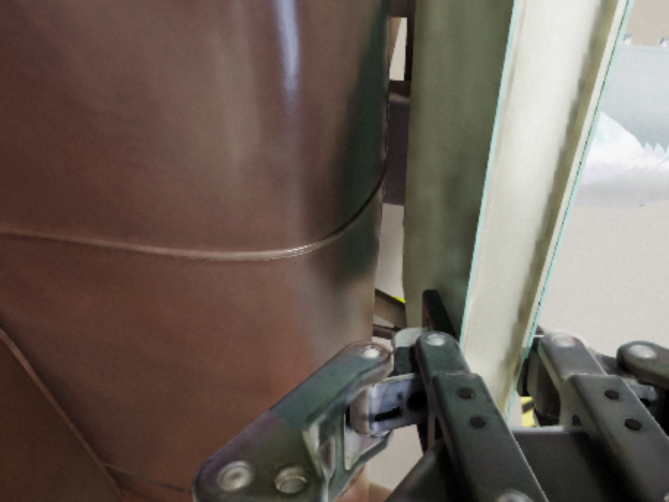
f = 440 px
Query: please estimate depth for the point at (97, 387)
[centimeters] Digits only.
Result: 31.6
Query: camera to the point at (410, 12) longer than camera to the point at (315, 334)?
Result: Yes.
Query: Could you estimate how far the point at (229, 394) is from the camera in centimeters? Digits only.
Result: 28.0
